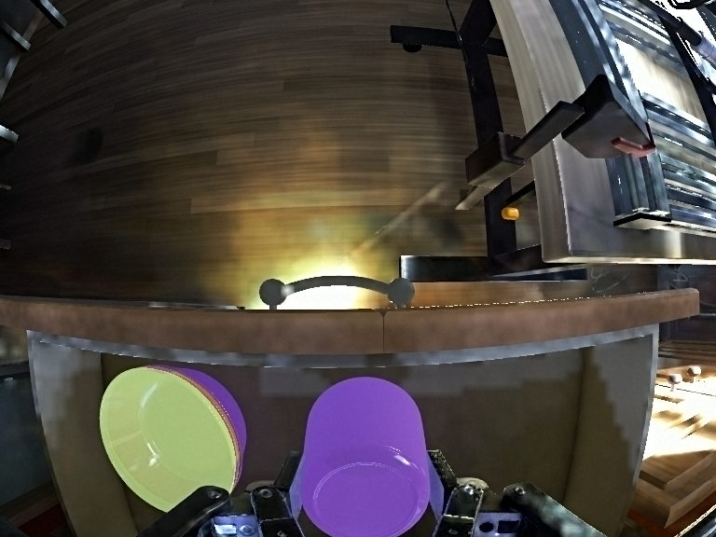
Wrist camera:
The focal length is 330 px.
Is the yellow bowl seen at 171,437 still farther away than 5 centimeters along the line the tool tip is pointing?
yes
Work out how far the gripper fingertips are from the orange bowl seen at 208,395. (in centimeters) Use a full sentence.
From the fingertips, the distance to the orange bowl seen at 208,395 comes to 11.5 centimeters.
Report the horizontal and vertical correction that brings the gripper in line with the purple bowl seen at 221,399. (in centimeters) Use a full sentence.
The horizontal and vertical correction to target the purple bowl seen at 221,399 is 10.0 centimeters to the left and 1.1 centimeters up.
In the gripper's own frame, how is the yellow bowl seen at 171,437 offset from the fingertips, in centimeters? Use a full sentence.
Using the gripper's own axes, the move from the fingertips to the yellow bowl seen at 171,437 is 16.2 centimeters to the left, 3.8 centimeters down and 8.2 centimeters forward.
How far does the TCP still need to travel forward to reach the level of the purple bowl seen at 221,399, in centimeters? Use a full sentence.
Measured along the approach axis, the fingertips are short of the purple bowl seen at 221,399 by 6.2 centimeters.
